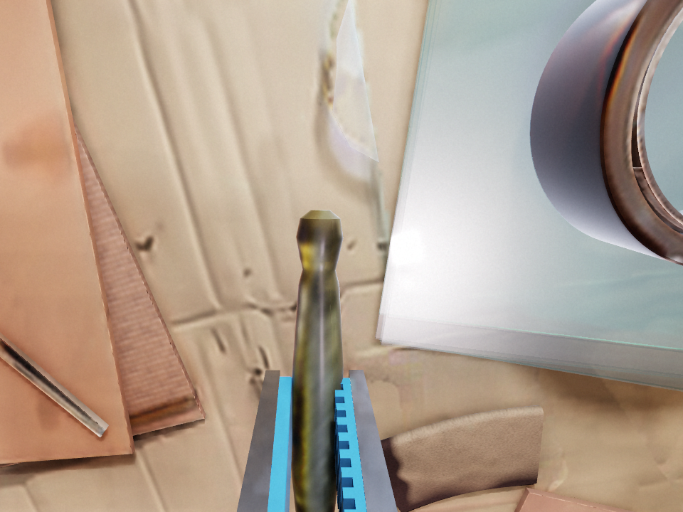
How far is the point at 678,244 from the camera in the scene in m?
0.132

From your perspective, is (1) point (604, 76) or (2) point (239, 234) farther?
(2) point (239, 234)

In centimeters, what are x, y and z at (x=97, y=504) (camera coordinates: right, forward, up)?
(-13.0, 20.5, -13.2)

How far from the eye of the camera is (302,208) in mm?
175

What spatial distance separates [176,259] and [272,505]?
5.14 inches

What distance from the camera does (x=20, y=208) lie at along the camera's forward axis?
0.522 feet

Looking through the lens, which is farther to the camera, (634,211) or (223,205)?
(223,205)

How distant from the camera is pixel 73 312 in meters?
0.171

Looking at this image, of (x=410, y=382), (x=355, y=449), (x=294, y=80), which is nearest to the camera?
(x=355, y=449)

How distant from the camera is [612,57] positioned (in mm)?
120

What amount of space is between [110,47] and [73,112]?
31 mm

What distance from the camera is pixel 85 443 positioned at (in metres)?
0.187

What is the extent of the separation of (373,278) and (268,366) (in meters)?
0.066

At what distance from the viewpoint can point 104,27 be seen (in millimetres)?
152

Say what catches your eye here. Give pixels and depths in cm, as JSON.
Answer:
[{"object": "brown sandpaper", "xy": [448, 465], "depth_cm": 20.5}, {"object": "brown tape roll", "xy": [571, 148], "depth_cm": 13.7}, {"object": "reddish-brown sheet", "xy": [169, 395], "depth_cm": 18.9}, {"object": "dark olive-yellow rod", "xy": [317, 491], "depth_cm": 9.9}, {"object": "glass pane", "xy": [480, 338], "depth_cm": 18.4}]

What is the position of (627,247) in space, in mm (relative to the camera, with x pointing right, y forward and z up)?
(98, 150, 3)

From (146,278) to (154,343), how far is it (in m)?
0.031

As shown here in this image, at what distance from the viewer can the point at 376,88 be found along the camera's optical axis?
0.545ft
